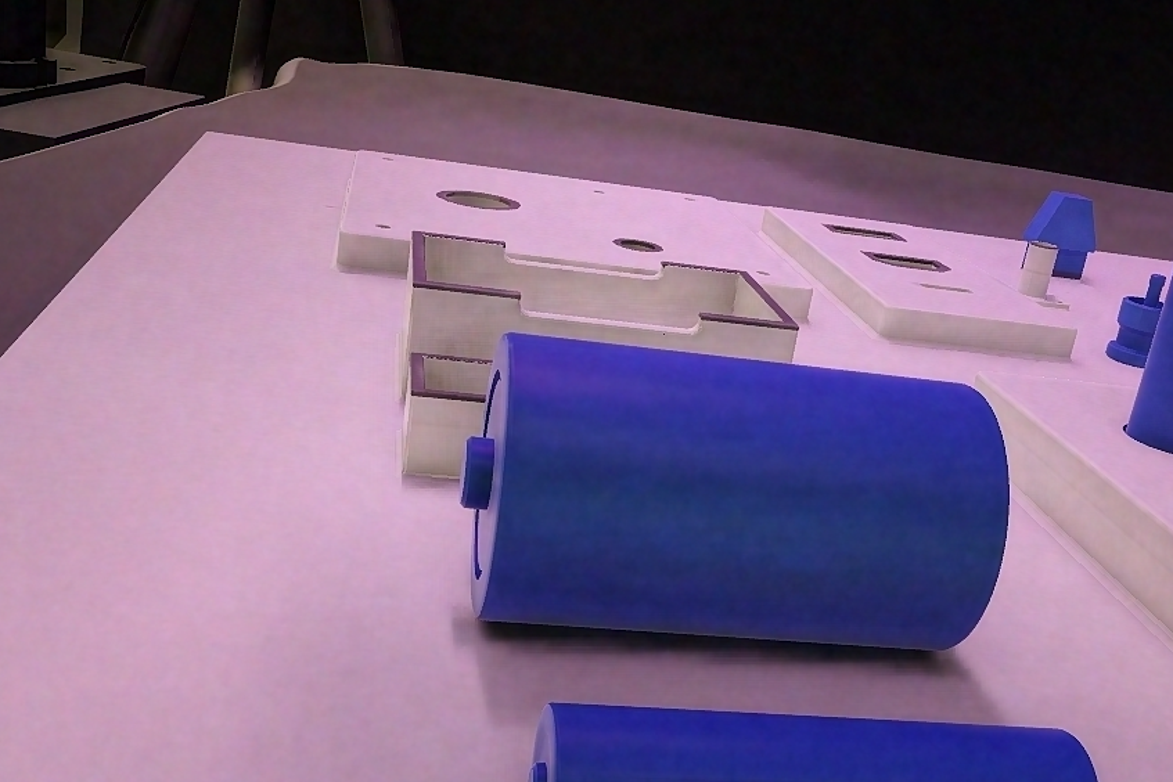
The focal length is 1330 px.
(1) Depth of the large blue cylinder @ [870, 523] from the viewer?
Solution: 146 mm
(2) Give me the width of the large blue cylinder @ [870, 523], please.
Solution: 32 mm
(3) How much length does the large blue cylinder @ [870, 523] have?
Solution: 62 mm
